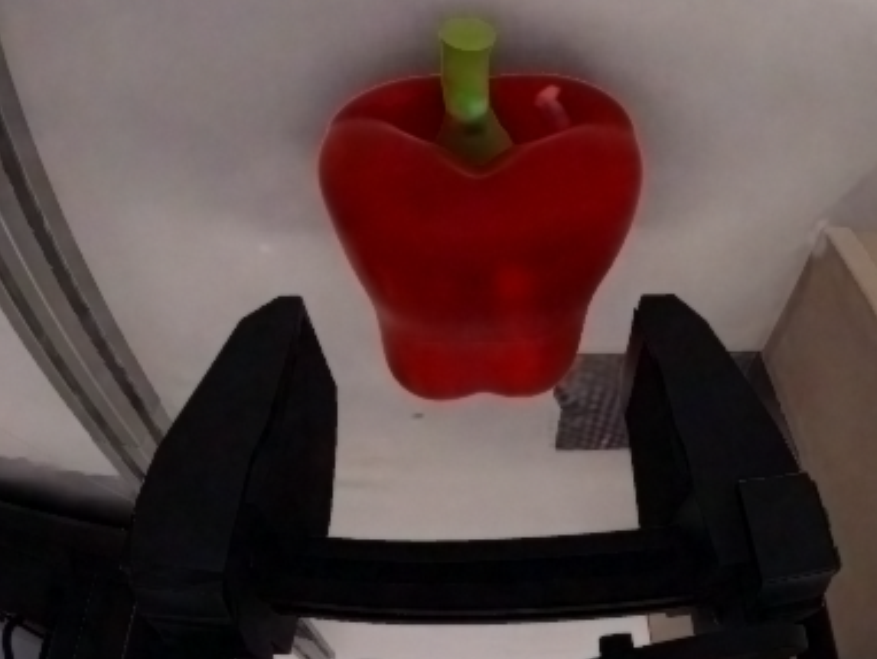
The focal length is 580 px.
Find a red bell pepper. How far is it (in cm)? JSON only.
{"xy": [506, 171], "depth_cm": 7.7}
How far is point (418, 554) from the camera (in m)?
0.068
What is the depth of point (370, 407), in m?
0.170
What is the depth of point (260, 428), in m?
0.071
